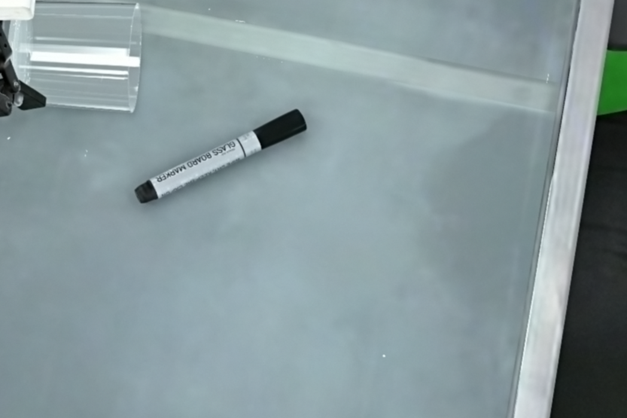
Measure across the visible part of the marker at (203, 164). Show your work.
Actual size ≈ 9.9 cm
Endpoints: (137, 196), (258, 139)
Apparent size = √((258 - 137)² + (196 - 139)²) = 134 px
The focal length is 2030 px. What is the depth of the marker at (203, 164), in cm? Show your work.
Depth = focal length · actual size / apparent size = 2030 · 9.9 / 134 = 150.0 cm
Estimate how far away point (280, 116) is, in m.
1.505
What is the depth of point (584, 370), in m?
2.043
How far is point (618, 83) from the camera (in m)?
2.534
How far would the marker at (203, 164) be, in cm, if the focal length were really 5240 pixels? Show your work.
Depth = focal length · actual size / apparent size = 5240 · 9.9 / 134 = 387.1 cm
